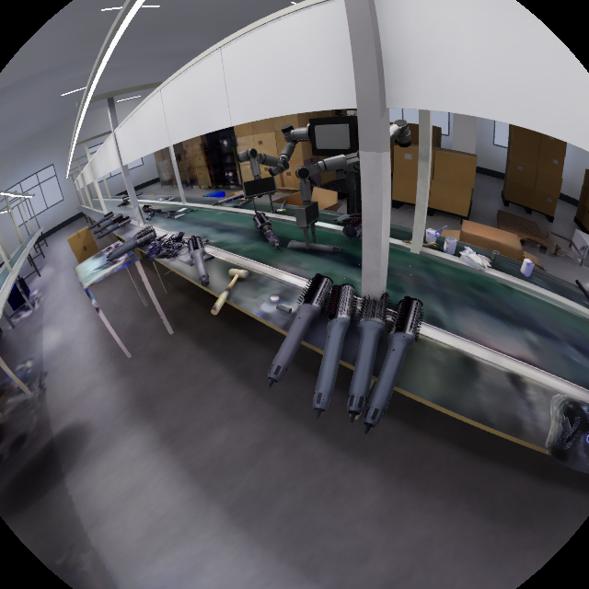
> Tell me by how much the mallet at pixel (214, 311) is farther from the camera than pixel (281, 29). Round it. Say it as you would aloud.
Sixteen inches
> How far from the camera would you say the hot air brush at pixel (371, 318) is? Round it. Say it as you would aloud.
Twenty-five inches
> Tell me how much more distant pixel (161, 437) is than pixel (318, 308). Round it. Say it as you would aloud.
Sixteen inches
